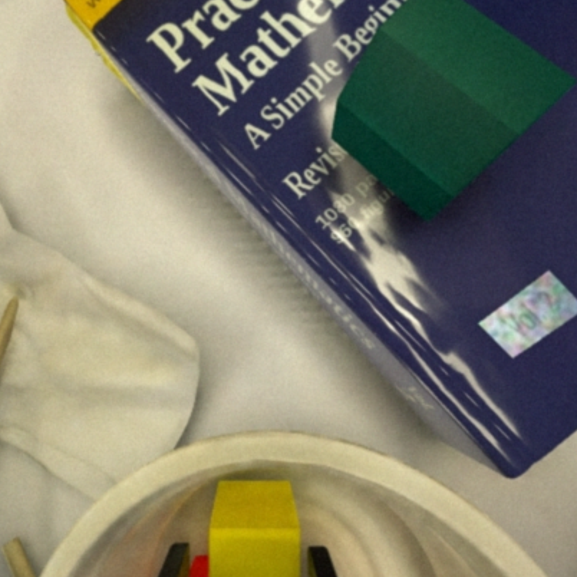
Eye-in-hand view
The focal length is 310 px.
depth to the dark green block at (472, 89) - 6.6cm
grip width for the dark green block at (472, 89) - 4.0cm
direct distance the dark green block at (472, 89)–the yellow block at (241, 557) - 14.0cm
